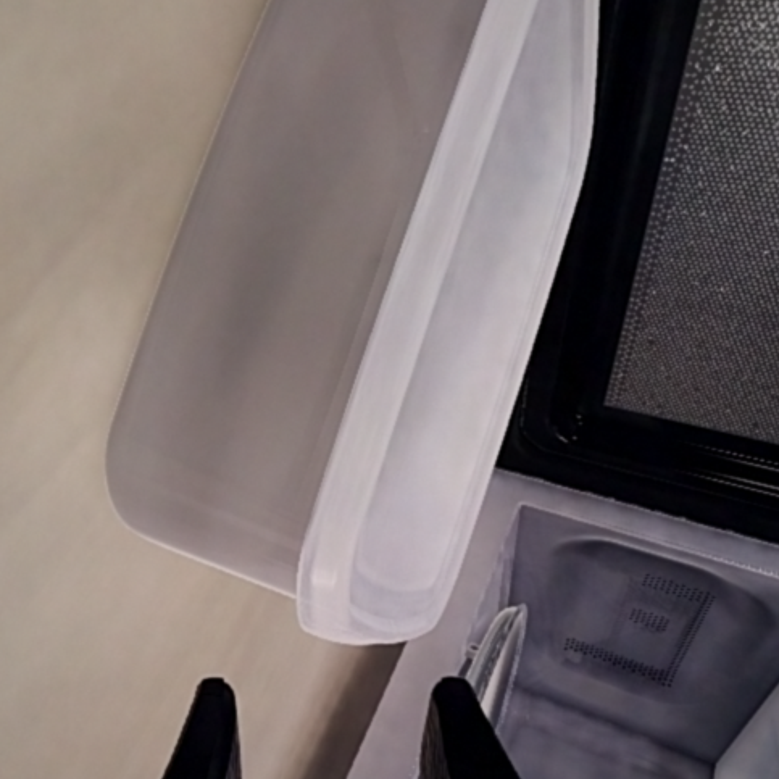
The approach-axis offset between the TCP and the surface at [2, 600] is 34 millimeters.
